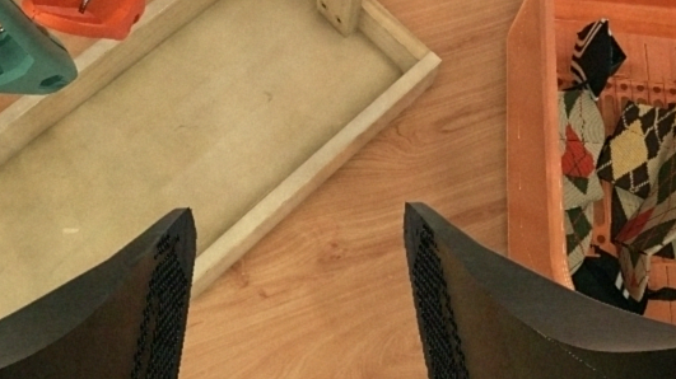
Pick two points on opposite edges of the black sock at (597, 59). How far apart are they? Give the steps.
Real span: about 6.8 cm
Opposite edges: (589, 90), (608, 20)
Span in pixels = sqrt((608 - 589)^2 + (90 - 20)^2) = 73 px
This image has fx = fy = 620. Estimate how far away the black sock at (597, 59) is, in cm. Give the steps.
Depth = focal length * real span / span in pixels = 620 * 6.8 / 73 = 57.8 cm
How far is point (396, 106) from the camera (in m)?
0.589
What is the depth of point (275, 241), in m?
0.580
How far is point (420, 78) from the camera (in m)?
0.583
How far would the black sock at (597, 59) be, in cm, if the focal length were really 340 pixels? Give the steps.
Depth = focal length * real span / span in pixels = 340 * 6.8 / 73 = 31.7 cm
